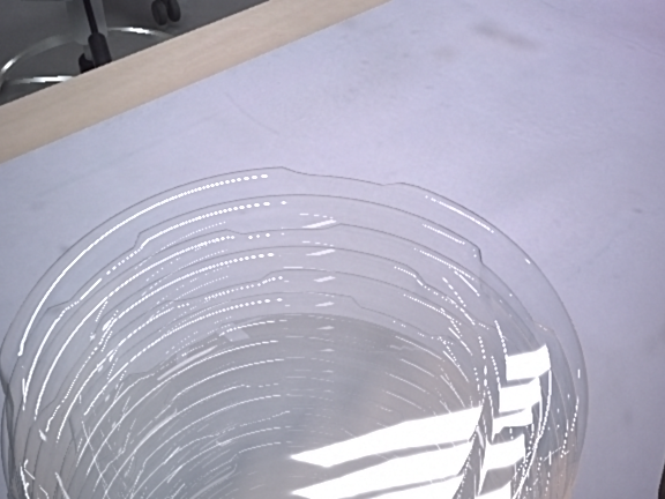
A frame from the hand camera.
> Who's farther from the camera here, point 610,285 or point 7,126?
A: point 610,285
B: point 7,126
B
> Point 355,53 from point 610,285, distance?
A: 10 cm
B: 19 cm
B
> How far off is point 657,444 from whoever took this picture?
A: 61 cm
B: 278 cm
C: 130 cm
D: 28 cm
D
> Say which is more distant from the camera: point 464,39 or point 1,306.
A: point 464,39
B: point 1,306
A
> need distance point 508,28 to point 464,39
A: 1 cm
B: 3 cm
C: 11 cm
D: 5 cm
B
